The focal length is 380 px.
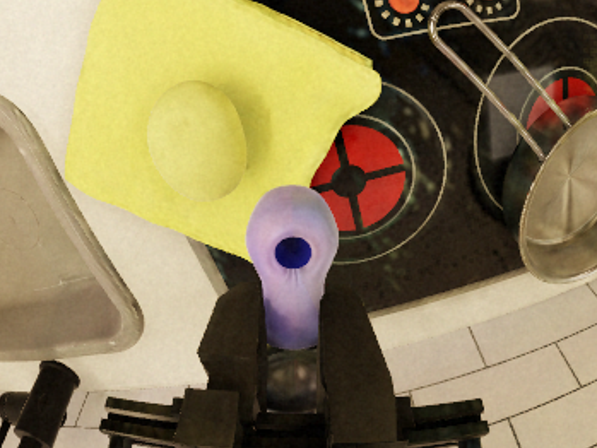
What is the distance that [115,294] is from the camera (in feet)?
0.641

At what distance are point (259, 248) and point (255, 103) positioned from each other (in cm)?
7.1

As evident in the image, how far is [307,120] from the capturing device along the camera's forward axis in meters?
0.141

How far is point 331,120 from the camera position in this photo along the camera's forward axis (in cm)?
14.1

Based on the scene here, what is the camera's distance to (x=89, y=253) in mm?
180

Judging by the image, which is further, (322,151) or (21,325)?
(21,325)

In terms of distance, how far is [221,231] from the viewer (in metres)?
0.167

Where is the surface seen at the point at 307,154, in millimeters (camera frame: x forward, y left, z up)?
(148, -3, 27)

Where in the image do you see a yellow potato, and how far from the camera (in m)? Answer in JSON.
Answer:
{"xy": [189, 110], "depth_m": 0.110}

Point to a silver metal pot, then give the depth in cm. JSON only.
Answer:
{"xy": [589, 192], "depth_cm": 17.1}

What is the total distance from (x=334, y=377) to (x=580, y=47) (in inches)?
6.94

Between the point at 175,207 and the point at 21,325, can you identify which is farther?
the point at 21,325

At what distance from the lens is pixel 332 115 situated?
0.140 m

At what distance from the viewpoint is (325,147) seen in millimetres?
147

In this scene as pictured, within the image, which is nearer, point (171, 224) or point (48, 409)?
point (171, 224)

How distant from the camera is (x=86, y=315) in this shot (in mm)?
244

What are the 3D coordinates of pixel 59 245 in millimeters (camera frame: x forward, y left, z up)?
(261, 190, -19)

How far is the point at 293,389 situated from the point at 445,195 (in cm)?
11.0

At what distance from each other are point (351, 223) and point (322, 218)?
0.090 meters
